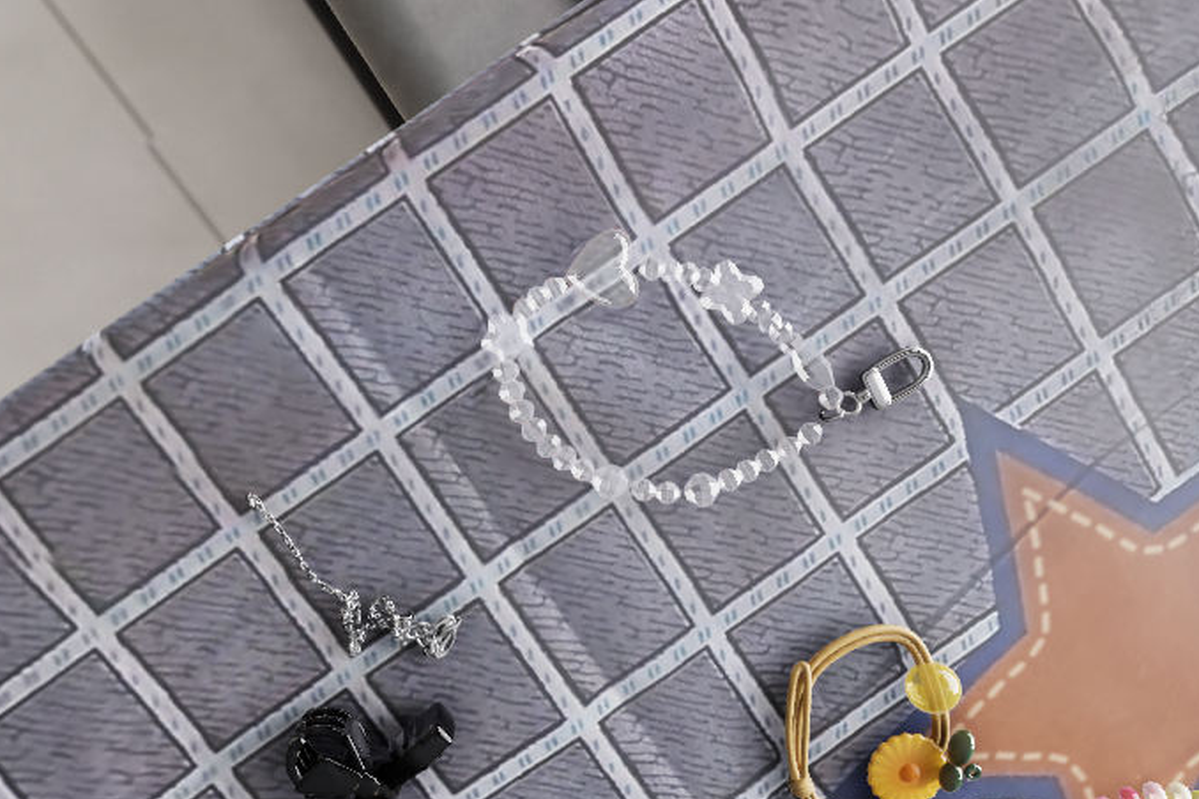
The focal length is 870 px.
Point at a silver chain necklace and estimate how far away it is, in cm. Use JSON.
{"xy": [391, 612], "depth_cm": 20.9}
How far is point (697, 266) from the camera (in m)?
0.21
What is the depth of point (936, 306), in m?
0.21
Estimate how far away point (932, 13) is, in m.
0.21
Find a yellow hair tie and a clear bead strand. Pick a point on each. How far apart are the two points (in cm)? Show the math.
Yellow hair tie: pixel (902, 762), depth ~ 22.1 cm
Clear bead strand: pixel (616, 283), depth ~ 20.2 cm
Gap in the image plane ~ 13.9 cm
Depth gap = 22.1 - 20.2 = 1.9 cm
Total distance = sqrt(gap in the image plane**2 + depth gap**2) = sqrt(13.9**2 + 1.9**2) = 14.0 cm
